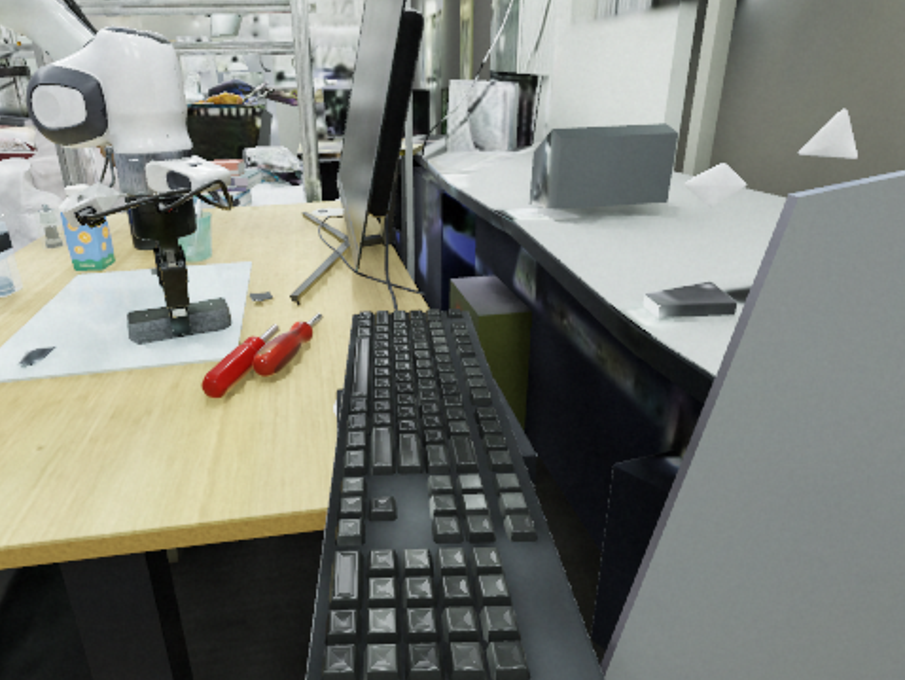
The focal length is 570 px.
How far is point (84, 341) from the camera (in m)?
0.735
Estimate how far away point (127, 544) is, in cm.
42.8
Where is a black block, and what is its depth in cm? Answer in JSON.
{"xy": [203, 322], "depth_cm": 74.4}
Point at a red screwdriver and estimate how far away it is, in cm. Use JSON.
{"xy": [245, 353], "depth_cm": 63.6}
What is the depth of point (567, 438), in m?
1.490
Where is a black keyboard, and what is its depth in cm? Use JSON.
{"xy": [461, 629], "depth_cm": 27.1}
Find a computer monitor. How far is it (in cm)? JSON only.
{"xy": [377, 197], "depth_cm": 84.7}
